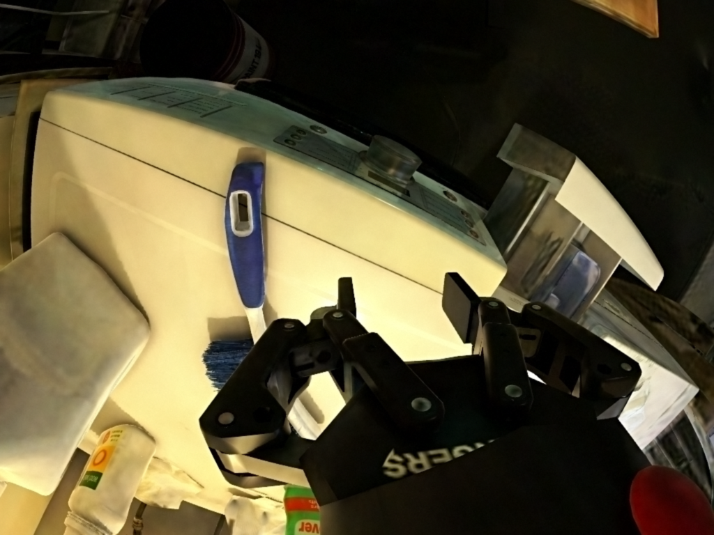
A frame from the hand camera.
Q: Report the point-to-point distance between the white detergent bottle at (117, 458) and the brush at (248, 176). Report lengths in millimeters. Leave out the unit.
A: 422
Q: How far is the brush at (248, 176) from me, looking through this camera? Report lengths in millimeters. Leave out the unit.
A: 209
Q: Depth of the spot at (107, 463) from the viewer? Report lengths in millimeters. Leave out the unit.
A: 297
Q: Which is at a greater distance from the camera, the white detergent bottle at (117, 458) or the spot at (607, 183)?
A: spot at (607, 183)
